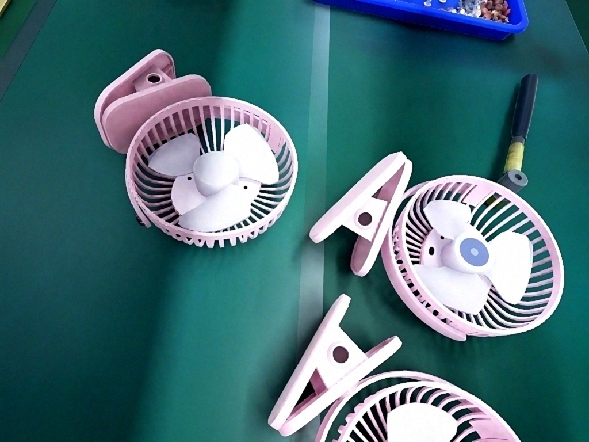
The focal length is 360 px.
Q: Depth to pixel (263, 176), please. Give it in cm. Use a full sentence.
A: The z-distance from the camera to pixel (263, 176) is 37.3 centimetres.
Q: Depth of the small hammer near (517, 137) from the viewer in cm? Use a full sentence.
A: The z-distance from the camera to the small hammer near (517, 137) is 45.5 centimetres.
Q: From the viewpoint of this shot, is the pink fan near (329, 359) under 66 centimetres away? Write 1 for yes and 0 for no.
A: 1
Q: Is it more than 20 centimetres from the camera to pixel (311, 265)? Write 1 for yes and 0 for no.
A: 1
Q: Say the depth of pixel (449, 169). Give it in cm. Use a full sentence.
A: In camera coordinates, pixel (449, 169) has a depth of 46.1 centimetres.
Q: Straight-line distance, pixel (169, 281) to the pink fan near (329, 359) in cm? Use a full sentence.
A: The distance from pixel (169, 281) to the pink fan near (329, 359) is 17.5 centimetres.
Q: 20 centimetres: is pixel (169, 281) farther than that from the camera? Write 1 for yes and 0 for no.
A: 1
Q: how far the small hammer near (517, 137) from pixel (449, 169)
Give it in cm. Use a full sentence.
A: Between the small hammer near (517, 137) and pixel (449, 169), the distance is 9.2 centimetres.
